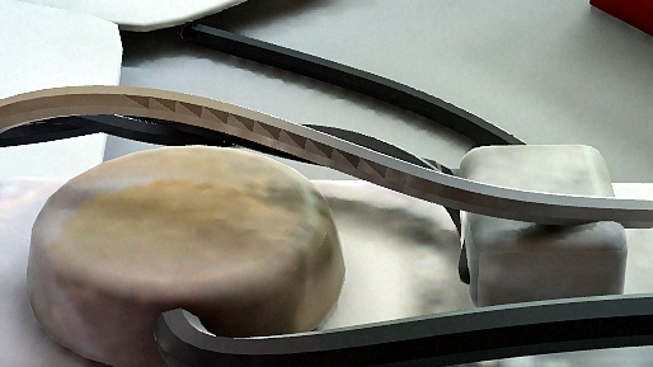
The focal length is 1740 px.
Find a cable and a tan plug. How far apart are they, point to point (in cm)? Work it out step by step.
Cable: at (611, 211), depth ≈ 23.6 cm
Tan plug: at (178, 224), depth ≈ 23.5 cm
Offset in the image plane ≈ 5.9 cm
Depth offset = 23.6 - 23.5 = 0.1 cm
Total distance = √(offset in the image plane² + depth offset²) = √(5.9² + 0.1²) = 5.9 cm
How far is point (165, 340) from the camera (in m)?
0.22
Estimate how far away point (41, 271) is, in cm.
23.1
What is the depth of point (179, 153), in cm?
25.2
